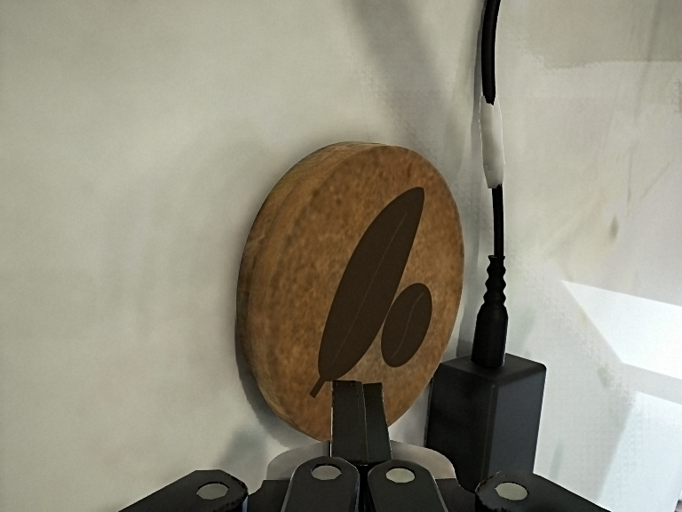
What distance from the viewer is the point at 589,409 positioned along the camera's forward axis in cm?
44.8

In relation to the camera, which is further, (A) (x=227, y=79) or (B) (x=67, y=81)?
(A) (x=227, y=79)

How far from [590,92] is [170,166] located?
0.822ft

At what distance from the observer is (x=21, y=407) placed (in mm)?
180

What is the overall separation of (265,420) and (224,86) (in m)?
0.107

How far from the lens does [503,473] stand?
129 millimetres

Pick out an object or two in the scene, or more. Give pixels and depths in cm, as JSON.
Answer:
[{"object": "brown coaster", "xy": [386, 247], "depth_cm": 24.2}]

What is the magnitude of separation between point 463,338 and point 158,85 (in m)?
0.185

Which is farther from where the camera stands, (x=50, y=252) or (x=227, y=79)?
(x=227, y=79)

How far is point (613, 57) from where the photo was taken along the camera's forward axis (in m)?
0.384

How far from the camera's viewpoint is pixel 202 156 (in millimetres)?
205

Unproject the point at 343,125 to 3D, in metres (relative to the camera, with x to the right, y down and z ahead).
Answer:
(0.001, -0.043, 0.244)

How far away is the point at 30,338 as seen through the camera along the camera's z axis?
7.01 inches

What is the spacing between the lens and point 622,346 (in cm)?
47.0

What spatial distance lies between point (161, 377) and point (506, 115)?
18.8 cm

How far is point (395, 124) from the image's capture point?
10.40 inches

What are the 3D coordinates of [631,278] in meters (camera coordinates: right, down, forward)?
(0.180, 0.014, 0.460)
